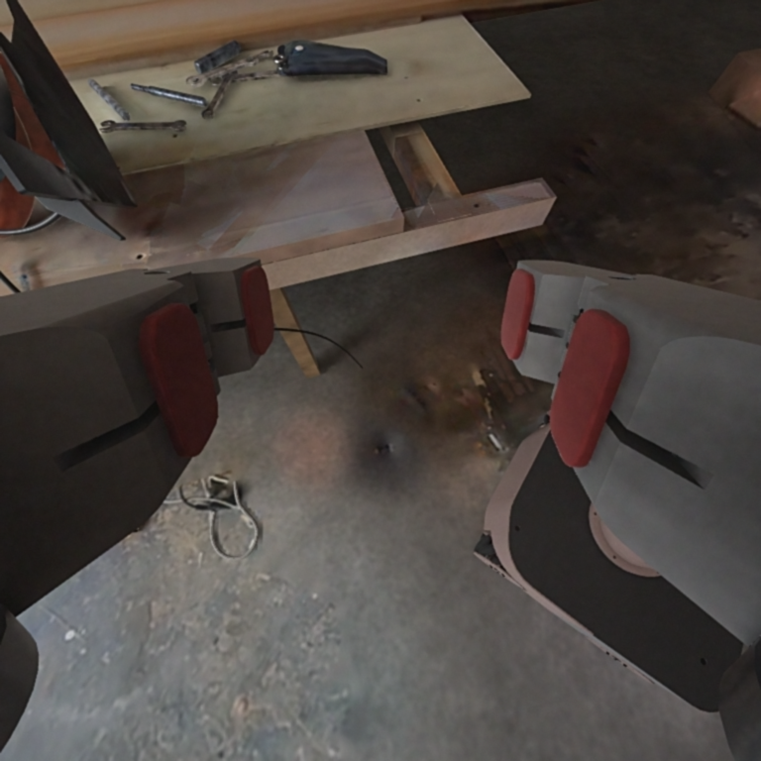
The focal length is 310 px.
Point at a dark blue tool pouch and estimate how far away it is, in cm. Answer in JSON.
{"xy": [301, 60], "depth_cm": 49.2}
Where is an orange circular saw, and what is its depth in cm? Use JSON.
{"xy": [41, 101], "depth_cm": 30.2}
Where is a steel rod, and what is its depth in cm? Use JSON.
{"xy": [189, 99], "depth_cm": 47.8}
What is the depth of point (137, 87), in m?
0.507
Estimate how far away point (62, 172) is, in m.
0.300
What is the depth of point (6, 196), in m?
0.347
